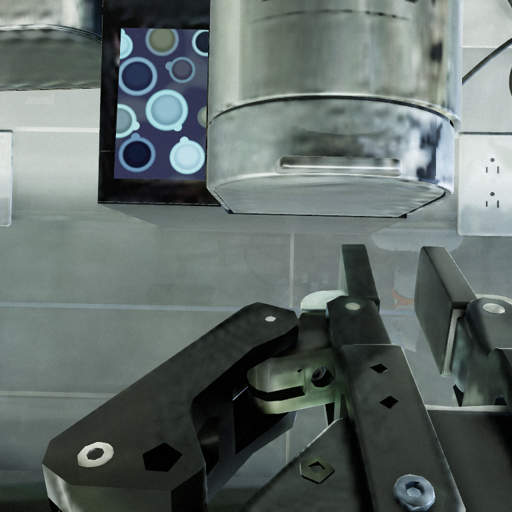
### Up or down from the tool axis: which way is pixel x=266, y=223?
Down

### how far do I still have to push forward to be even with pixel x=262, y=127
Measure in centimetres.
Approx. 8.1 centimetres

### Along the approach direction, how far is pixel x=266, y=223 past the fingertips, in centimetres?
Approx. 27.9 centimetres

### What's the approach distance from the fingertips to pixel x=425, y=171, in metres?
Approx. 0.079 metres

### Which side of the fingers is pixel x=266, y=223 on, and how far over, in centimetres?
Left by 5.3 centimetres

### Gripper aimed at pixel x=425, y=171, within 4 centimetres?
Yes

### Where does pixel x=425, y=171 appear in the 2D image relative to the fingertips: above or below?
Above

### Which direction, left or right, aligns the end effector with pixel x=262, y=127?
Left

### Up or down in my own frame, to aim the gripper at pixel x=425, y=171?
Up

